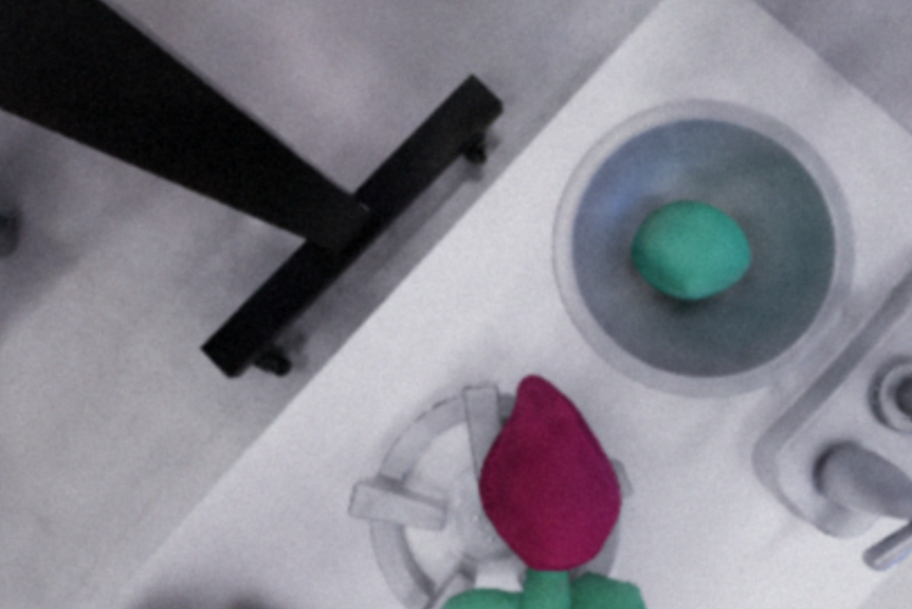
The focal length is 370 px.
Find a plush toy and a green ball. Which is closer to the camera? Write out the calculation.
Plush toy: pixel (531, 486), depth ≈ 13.9 cm
Green ball: pixel (692, 268), depth ≈ 20.7 cm
Depths: 13.9 < 20.7
Answer: plush toy
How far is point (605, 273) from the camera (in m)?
0.258
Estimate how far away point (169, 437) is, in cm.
65.1
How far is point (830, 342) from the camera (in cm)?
20.0
